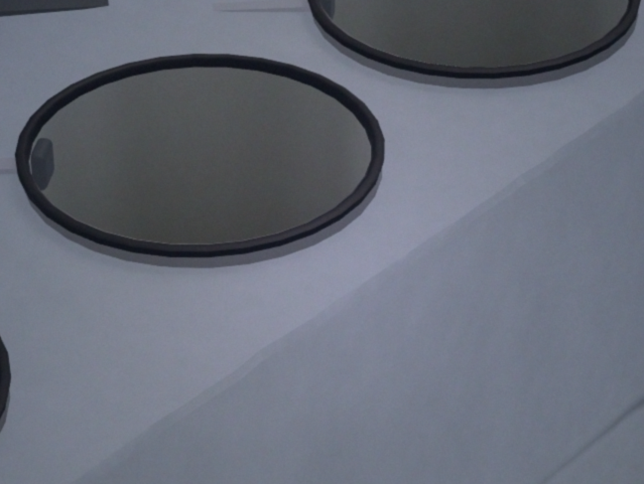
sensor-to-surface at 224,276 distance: 0.34 metres
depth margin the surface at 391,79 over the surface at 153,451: 0.07 metres
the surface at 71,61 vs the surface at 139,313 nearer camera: The surface at 139,313
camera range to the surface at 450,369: 0.37 metres
